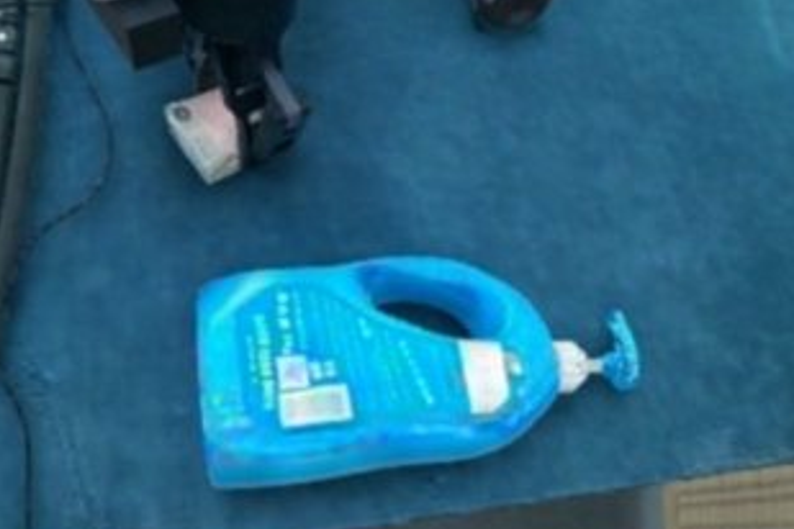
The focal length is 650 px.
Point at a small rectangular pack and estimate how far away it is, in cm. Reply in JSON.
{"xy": [204, 121], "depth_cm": 44.2}
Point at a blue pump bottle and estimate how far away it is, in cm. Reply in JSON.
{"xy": [296, 404], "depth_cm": 35.9}
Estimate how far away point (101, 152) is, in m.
0.447
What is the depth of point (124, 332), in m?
0.413
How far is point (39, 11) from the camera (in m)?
0.454
